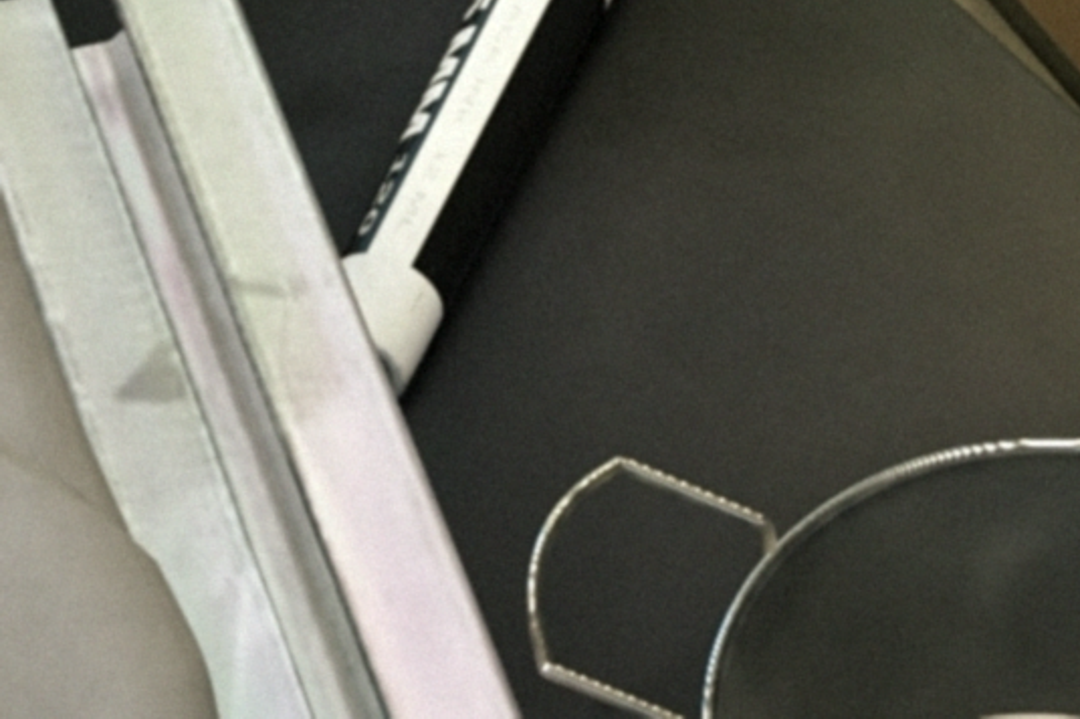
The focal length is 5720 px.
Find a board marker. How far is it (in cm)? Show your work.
Position in the image: (465, 144)
Edge pixels: (450, 47), (554, 100)
Span in the image = √((554 − 450)² + (100 − 47)²) = 117 px
Actual span ≈ 1.7 cm
Distance = focal length × actual span / span in the image = 5720 × 1.7 / 117 = 83.1 cm
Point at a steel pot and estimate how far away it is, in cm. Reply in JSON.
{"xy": [1060, 524], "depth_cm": 73.4}
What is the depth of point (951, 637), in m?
0.739
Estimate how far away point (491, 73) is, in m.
0.805
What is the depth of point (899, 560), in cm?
72.9
